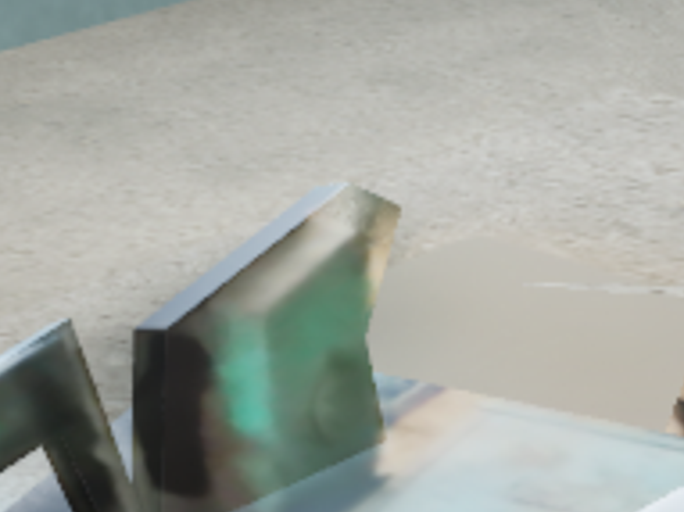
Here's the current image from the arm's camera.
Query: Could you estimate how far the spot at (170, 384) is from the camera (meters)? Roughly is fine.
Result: 2.1 metres
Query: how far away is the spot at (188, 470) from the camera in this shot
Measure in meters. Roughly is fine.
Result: 2.1 metres
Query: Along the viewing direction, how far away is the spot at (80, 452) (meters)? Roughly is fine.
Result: 2.0 metres
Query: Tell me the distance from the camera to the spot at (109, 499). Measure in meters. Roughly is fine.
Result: 2.0 metres
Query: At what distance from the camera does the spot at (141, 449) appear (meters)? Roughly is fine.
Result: 2.1 metres
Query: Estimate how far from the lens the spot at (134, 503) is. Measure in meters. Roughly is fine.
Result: 2.1 metres
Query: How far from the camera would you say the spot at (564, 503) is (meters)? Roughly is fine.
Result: 2.1 metres
